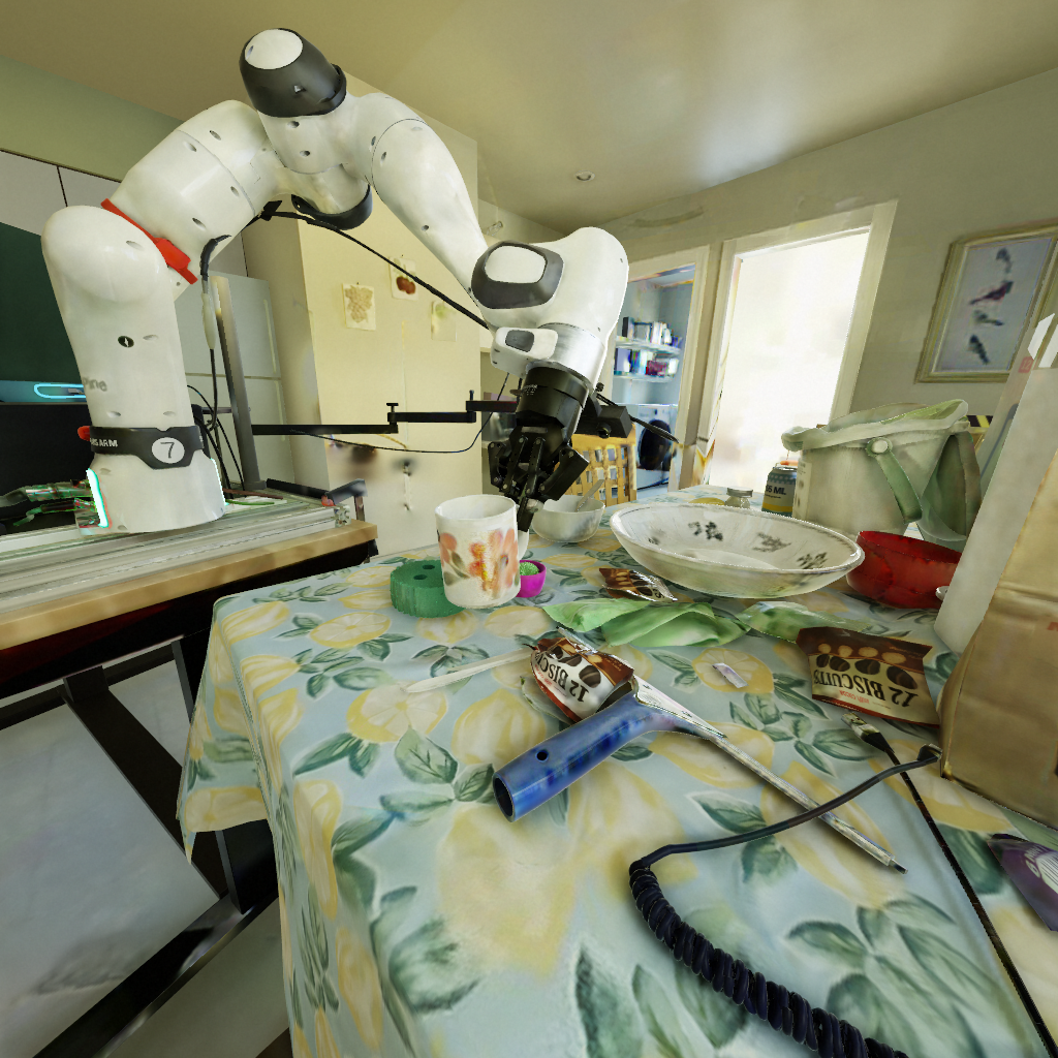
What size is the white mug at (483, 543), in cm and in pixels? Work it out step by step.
Real size ≈ 12.6 cm
Edges: (477, 495), (492, 607)
Apparent size = √((492 − 477)² + (607 − 495)²) = 113 px
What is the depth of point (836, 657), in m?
0.391
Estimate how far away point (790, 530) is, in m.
0.688
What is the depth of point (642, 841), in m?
0.246
